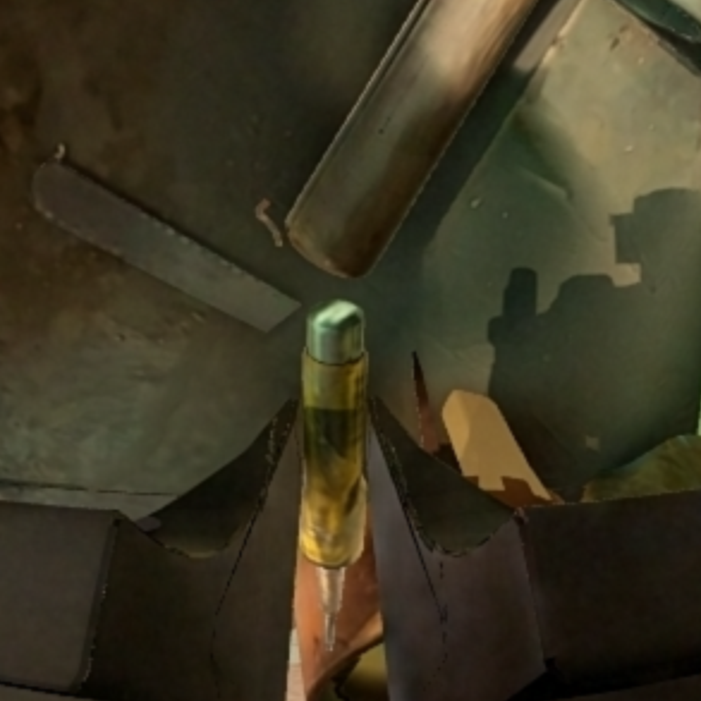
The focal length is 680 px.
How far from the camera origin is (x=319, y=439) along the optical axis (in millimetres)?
143

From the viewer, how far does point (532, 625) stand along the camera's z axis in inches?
1.32

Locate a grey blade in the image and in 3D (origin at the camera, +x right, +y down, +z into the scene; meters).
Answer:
(161,254), at (-0.073, -0.036, 0.254)

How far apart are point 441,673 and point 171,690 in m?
0.028

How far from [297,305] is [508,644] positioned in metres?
0.243

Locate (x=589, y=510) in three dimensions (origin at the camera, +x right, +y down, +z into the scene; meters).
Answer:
(0.013, 0.009, 0.036)

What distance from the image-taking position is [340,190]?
21.7cm

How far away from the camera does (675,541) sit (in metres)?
0.035

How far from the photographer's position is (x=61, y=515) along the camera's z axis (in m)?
0.037

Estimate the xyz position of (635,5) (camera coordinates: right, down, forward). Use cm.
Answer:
(10.7, -12.5, 21.5)

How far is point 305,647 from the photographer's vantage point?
0.259 meters

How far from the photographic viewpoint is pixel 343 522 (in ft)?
0.510

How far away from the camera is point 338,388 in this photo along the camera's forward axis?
13.5cm

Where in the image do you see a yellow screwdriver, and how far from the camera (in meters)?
(340, 338), 0.130 meters
